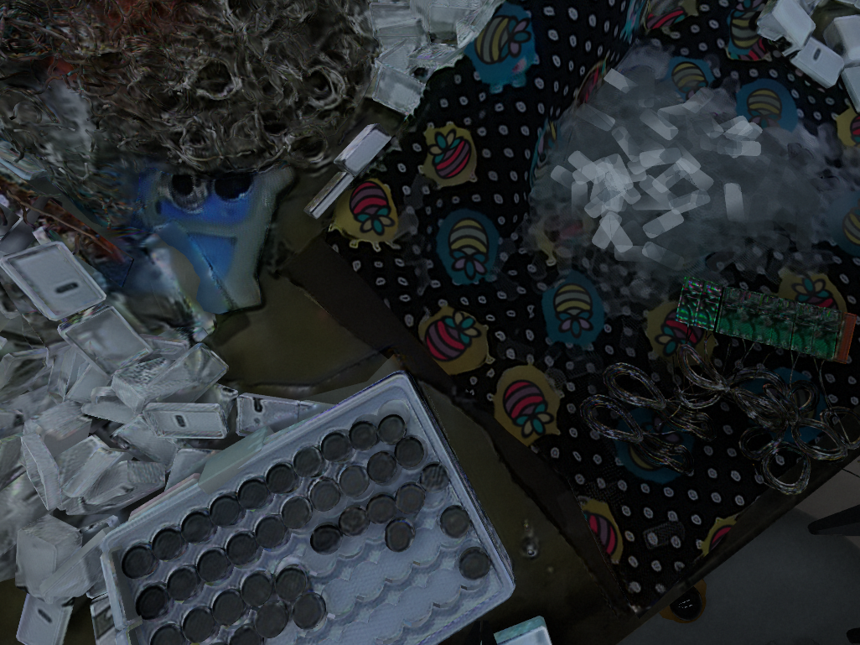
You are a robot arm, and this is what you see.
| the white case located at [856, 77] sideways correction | Right by 19.6 centimeters |
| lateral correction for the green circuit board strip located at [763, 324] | Right by 12.6 centimeters |
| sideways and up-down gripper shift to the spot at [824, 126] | Right by 17.7 centimeters and up by 20.0 centimeters |
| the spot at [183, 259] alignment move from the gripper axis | Left by 14.4 centimeters and up by 12.9 centimeters |
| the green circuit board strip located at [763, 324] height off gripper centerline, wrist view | Up by 9.8 centimeters |
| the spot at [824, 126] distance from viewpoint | 23.2 centimeters |
